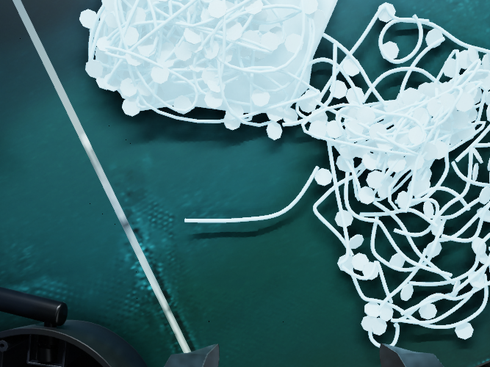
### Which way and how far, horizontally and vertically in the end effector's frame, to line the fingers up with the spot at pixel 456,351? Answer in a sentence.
The alignment correction needed for the spot at pixel 456,351 in the gripper frame is 4.0 inches to the right and 1.7 inches down.

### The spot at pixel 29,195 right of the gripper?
no

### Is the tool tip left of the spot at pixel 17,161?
no

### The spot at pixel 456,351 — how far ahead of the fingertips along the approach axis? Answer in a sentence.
The along-axis distance from the fingertips to the spot at pixel 456,351 works out to 5.2 inches.

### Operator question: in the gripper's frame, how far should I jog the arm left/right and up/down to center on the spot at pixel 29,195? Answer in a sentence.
The sideways and vertical offset from the gripper's axis to the spot at pixel 29,195 is 6.5 inches to the left and 2.0 inches up.

